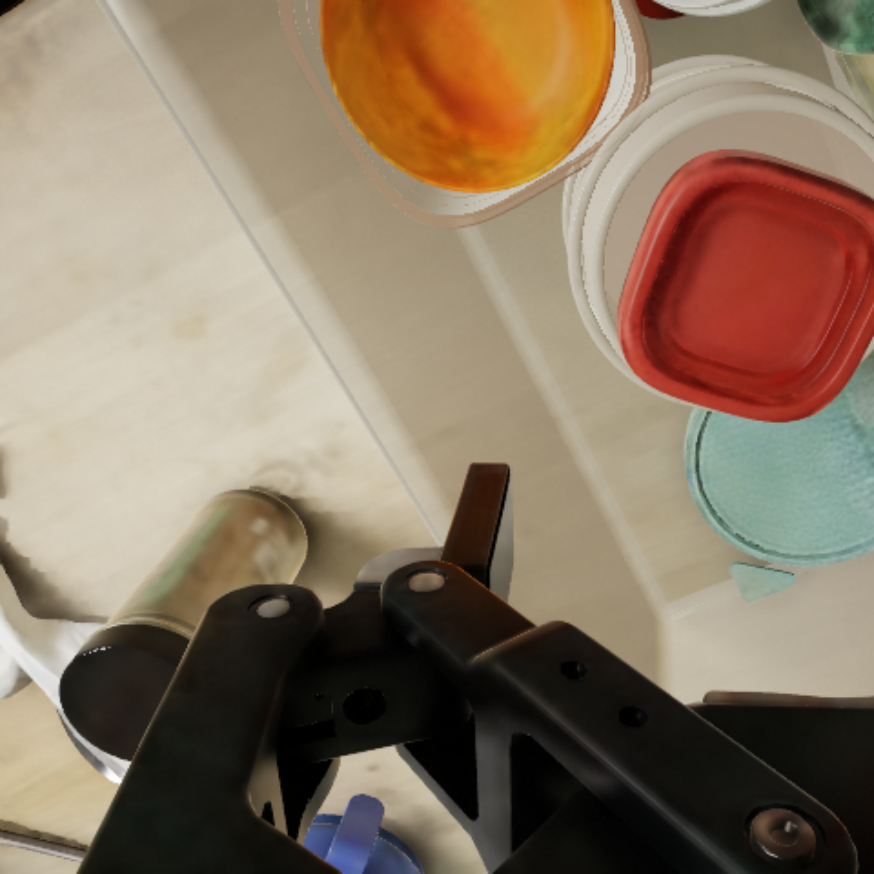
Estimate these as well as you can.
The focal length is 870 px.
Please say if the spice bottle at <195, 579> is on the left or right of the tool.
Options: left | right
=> left
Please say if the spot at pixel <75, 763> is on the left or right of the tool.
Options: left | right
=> left
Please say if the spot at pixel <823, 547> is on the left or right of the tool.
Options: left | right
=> right
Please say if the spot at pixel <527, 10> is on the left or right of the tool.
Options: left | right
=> left
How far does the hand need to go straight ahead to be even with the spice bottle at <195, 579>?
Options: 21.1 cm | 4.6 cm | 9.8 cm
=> 9.8 cm
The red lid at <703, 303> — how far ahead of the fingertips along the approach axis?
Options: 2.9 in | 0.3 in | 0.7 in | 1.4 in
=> 2.9 in
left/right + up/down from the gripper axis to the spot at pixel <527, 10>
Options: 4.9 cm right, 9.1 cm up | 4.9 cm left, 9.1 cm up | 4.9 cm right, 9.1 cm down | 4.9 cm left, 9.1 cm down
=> 4.9 cm left, 9.1 cm up
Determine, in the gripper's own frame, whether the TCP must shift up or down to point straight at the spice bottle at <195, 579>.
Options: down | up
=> down
